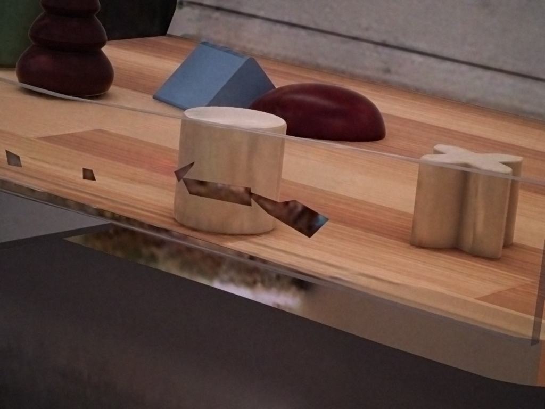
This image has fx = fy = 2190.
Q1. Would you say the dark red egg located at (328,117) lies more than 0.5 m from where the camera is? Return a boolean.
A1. true

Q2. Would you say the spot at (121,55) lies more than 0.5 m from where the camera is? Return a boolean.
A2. true

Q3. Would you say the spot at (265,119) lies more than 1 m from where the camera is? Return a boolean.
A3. false

